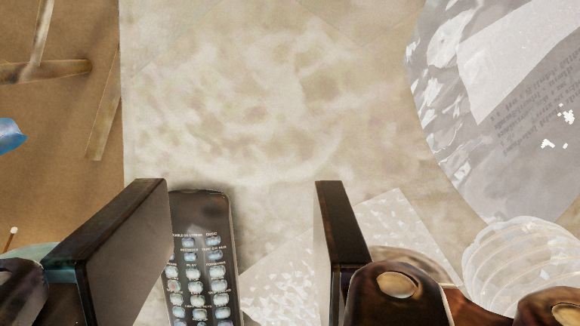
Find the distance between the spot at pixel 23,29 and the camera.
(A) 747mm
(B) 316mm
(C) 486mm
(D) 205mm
(A)
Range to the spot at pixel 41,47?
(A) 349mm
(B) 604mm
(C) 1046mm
(B)
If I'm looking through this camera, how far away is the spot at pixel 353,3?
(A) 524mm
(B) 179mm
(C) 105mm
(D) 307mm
(B)
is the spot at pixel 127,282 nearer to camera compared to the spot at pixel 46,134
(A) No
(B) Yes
(B)
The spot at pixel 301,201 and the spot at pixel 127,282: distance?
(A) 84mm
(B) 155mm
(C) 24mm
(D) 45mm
(B)
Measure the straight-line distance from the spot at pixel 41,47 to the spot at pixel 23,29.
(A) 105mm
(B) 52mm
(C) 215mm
(C)
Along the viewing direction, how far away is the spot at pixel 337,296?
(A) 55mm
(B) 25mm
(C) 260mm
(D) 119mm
(A)
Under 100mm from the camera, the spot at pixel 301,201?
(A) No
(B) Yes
(A)
